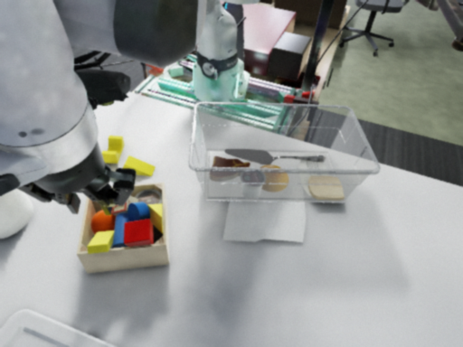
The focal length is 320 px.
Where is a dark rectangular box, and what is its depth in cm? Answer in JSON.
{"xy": [293, 53], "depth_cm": 112.2}
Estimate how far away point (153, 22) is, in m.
0.235
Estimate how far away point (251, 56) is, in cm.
118.0
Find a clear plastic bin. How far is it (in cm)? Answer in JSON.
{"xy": [272, 185], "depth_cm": 60.1}
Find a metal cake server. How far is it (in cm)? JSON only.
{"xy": [244, 153], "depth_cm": 71.8}
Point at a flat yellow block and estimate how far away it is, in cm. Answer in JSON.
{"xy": [96, 245], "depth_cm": 47.4}
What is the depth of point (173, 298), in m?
0.506
